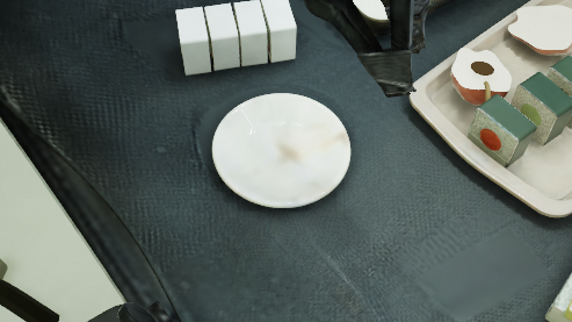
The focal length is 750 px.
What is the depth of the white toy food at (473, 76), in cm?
56.2
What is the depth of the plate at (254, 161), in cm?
53.8
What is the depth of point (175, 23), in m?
0.627
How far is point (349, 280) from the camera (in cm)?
48.9
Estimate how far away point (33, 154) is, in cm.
55.2
